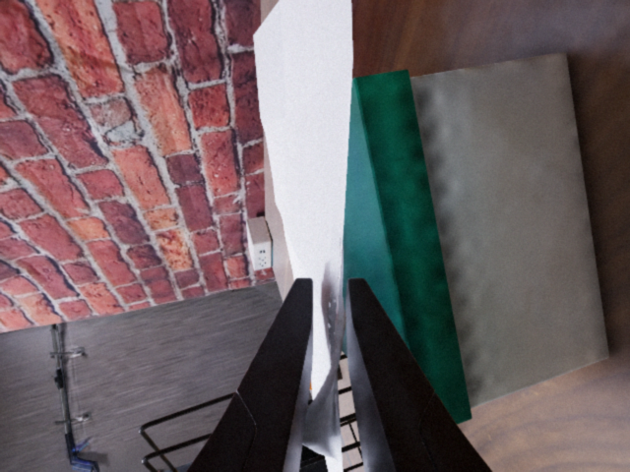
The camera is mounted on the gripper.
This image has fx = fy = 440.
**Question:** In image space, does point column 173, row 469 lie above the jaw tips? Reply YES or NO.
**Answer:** NO

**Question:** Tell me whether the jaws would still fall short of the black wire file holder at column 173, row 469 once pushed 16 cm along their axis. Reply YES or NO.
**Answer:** NO

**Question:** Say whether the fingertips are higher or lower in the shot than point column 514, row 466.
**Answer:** higher

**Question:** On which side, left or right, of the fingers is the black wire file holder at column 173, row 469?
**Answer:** left

